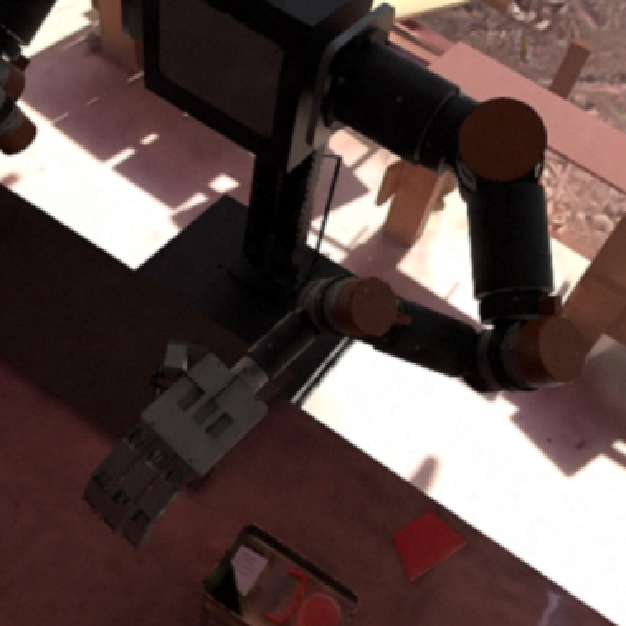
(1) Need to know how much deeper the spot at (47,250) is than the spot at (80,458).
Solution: 0.20 m
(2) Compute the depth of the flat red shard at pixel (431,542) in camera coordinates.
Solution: 1.21 m
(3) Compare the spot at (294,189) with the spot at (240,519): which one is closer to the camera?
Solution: The spot at (240,519)
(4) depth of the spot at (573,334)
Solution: 1.00 m
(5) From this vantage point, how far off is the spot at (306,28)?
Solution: 1.11 m
